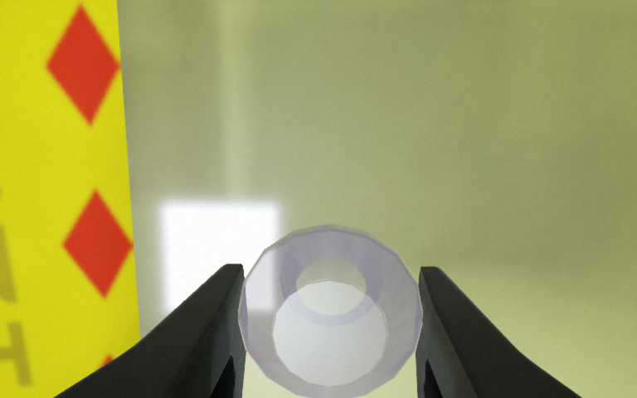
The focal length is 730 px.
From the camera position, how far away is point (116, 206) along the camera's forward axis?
0.414 feet

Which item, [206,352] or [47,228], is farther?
[47,228]

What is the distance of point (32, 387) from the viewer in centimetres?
13.5

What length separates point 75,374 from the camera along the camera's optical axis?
134 mm

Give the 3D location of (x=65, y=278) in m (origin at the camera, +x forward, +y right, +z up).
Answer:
(0.129, -0.045, -0.014)

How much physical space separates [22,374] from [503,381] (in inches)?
3.75

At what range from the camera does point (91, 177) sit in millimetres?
125

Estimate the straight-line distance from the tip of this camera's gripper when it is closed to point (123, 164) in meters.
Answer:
0.04

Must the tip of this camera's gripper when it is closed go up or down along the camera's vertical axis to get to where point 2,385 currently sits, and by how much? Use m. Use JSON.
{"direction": "down", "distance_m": 0.019}

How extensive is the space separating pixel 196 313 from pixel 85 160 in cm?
4.5

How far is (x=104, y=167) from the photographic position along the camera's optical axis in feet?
0.41

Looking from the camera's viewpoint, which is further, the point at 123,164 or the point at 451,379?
the point at 123,164

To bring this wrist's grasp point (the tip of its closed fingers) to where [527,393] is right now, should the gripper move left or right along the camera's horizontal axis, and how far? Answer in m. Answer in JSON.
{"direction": "right", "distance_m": 0.018}

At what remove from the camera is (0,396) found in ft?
0.44

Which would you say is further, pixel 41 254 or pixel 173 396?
pixel 41 254

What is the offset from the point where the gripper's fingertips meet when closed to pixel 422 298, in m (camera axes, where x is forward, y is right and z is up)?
(-0.009, 0.013, 0.001)

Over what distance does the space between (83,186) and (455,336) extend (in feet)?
0.23

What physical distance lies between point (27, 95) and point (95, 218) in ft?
0.08

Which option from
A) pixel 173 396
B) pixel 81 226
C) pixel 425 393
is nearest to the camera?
pixel 173 396

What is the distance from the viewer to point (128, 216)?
126 mm

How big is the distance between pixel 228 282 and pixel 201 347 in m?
0.02

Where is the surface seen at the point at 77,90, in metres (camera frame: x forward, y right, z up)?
(0.122, -0.040, 0.018)

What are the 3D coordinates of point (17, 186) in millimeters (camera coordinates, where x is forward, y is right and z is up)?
(126, -52, 2)

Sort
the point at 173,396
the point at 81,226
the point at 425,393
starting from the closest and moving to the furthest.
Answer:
1. the point at 173,396
2. the point at 425,393
3. the point at 81,226

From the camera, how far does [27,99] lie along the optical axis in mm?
122

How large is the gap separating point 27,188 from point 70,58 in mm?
24

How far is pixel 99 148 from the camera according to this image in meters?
0.12
